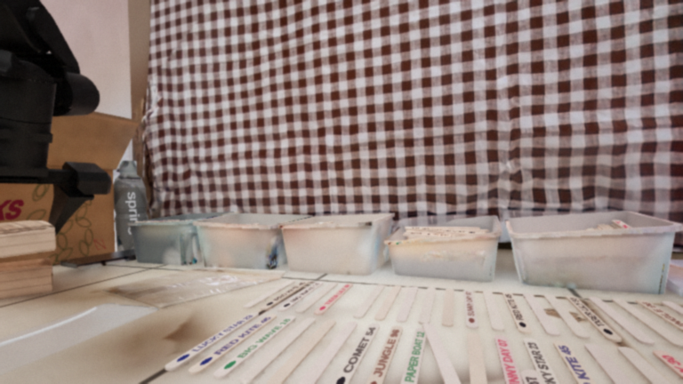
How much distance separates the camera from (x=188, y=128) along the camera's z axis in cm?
77.2

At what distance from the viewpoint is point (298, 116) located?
2.229ft

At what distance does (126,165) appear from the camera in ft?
2.544

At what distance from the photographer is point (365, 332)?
0.292 metres

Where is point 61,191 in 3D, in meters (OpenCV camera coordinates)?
(-0.358, -0.001, 0.442)

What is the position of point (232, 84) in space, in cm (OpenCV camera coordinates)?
(-23.1, -22.9, 73.3)

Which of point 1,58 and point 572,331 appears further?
point 1,58

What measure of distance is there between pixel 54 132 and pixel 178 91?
0.256 m

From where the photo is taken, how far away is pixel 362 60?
625mm

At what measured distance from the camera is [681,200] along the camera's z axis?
475 mm

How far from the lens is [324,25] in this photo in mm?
648

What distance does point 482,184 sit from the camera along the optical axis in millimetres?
569

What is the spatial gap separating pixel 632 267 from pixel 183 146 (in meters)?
0.805

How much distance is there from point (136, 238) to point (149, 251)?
0.037 m

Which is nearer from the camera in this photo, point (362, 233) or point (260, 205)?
point (362, 233)

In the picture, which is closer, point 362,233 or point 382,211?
point 362,233

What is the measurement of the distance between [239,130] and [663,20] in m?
0.709

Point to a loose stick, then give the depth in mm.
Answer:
(347, 330), 297 mm
